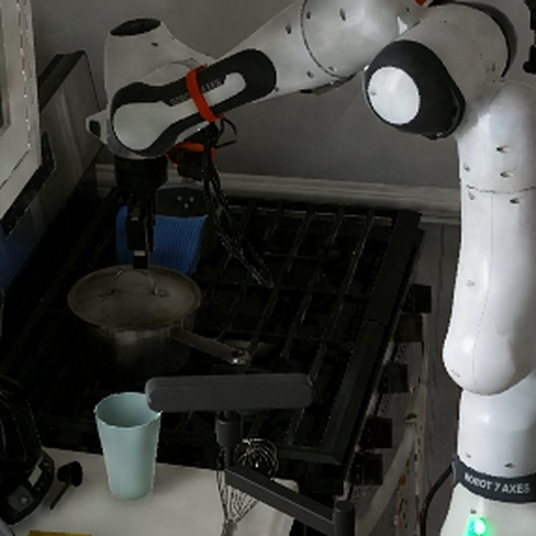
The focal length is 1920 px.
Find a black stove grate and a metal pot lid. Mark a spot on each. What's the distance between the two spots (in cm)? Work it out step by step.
Black stove grate: pixel (335, 441), depth ≈ 262.4 cm
Metal pot lid: pixel (148, 303), depth ≈ 276.5 cm
Offset in the image plane ≈ 31.3 cm
Depth offset = 276.5 − 262.4 = 14.1 cm
Distance = √(offset in the image plane² + depth offset²) = √(31.3² + 14.1²) = 34.3 cm
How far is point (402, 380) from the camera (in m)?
2.94
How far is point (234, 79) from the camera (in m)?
2.33
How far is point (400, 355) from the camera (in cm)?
316.3
